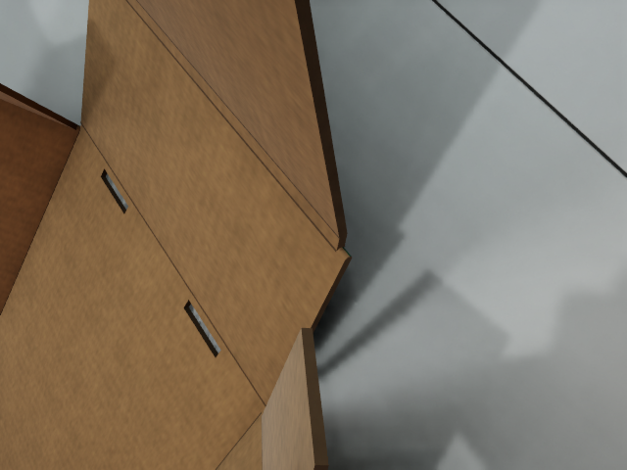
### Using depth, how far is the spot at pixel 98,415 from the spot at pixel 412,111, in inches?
7.9 inches.

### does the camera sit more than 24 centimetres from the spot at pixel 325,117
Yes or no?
No.

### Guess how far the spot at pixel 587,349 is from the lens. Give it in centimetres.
14.5 centimetres.

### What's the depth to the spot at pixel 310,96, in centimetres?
11.1 centimetres.

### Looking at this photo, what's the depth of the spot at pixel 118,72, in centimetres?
23.9 centimetres.

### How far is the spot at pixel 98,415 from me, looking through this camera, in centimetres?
27.8 centimetres.

